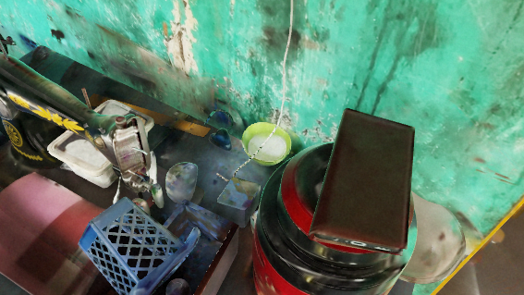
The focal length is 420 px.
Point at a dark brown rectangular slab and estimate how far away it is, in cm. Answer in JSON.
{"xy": [370, 153], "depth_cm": 47.7}
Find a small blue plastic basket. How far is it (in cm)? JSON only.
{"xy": [113, 213], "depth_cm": 52.9}
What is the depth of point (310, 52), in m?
0.668
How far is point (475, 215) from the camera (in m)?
0.711
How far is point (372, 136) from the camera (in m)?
0.493
